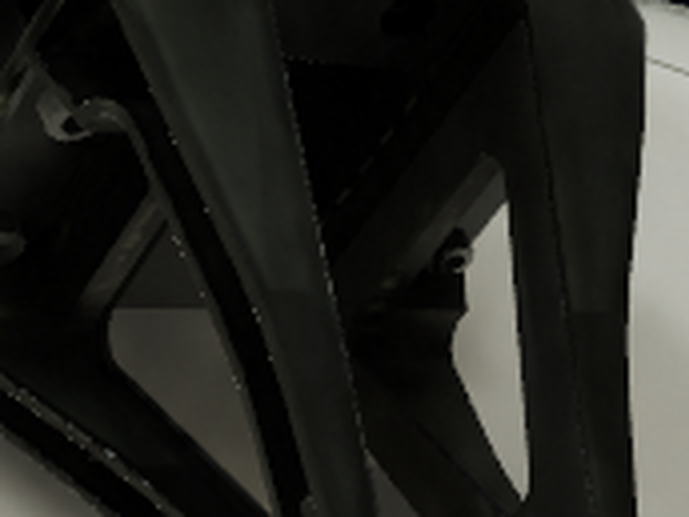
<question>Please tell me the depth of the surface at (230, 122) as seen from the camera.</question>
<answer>Roughly 24.3 centimeters</answer>
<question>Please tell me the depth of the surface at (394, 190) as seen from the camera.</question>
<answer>Roughly 29.1 centimeters</answer>
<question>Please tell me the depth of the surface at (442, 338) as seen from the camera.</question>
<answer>Roughly 30.7 centimeters</answer>
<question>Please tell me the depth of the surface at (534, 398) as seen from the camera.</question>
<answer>Roughly 26.5 centimeters</answer>
